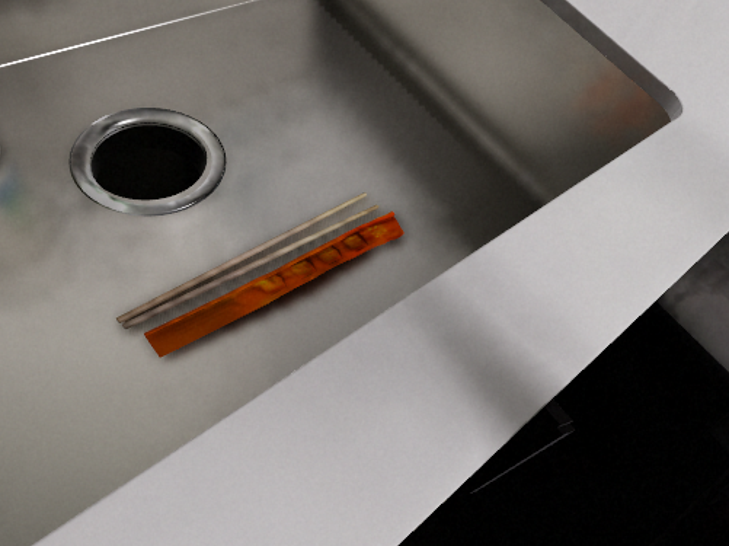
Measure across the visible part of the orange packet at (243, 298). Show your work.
Real size ≈ 21.3 cm
Edge pixels: (151, 345), (397, 222)
Size in pixels = √((397 − 151)² + (345 − 222)²) = 275 px
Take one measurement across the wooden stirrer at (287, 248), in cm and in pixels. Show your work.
Real size ≈ 22.0 cm
Edge pixels: (123, 327), (378, 206)
Size in pixels = √((378 − 123)² + (327 − 206)²) = 282 px
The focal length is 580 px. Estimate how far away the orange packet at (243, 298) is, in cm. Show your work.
Depth = focal length × real size / size in pixels = 580 × 21.3 / 275 = 44.9 cm
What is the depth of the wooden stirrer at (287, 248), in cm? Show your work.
Depth = focal length × real size / size in pixels = 580 × 22.0 / 282 = 45.2 cm
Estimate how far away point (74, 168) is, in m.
0.455
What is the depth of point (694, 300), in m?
1.523
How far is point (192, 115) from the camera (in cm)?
51.4
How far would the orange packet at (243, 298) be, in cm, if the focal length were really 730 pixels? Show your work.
Depth = focal length × real size / size in pixels = 730 × 21.3 / 275 = 56.5 cm
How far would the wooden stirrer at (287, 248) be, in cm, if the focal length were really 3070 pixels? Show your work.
Depth = focal length × real size / size in pixels = 3070 × 22.0 / 282 = 239.5 cm
